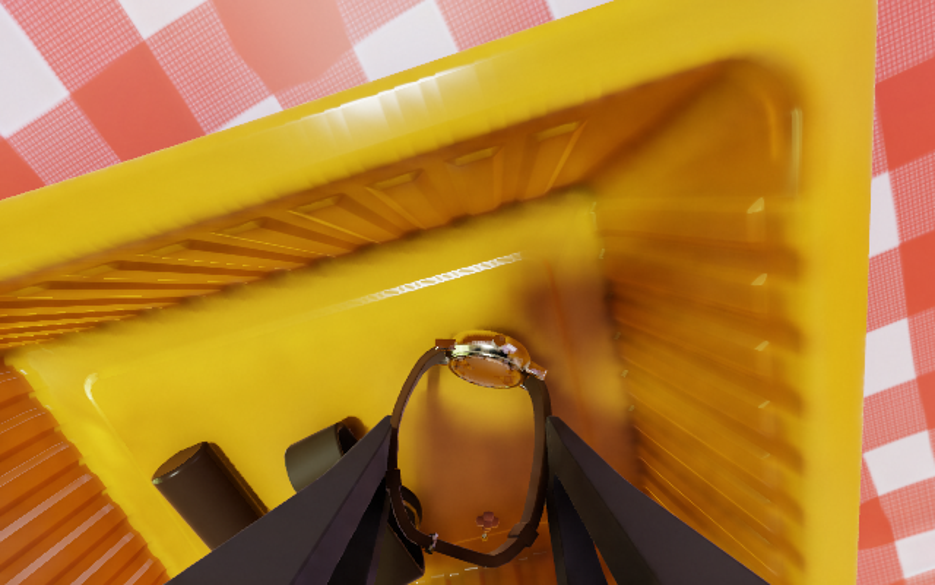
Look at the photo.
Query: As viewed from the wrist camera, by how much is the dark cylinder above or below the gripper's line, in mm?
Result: down 46 millimeters
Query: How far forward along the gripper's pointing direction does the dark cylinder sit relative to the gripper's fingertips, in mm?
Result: 9 millimeters
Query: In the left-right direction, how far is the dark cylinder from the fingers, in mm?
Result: left 88 millimeters
